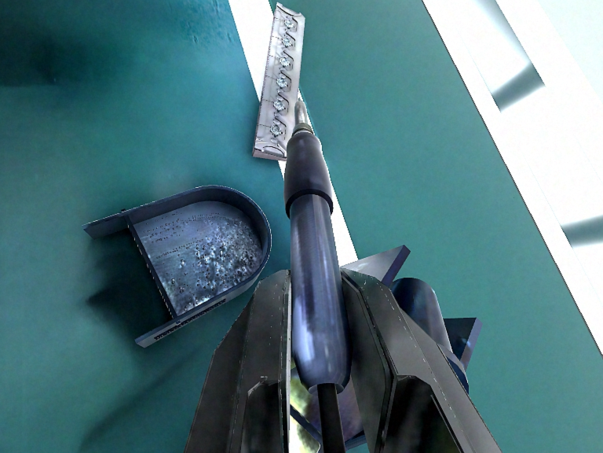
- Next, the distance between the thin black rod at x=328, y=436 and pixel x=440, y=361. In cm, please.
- Roughly 2.7 centimetres
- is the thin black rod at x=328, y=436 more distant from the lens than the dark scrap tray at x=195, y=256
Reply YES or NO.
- NO
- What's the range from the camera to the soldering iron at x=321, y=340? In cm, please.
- Roughly 7.0 centimetres
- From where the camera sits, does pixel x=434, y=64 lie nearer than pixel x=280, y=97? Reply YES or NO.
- NO
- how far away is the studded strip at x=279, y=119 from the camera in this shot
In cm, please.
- Roughly 27.6 centimetres
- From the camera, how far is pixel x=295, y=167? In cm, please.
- Roughly 12.7 centimetres
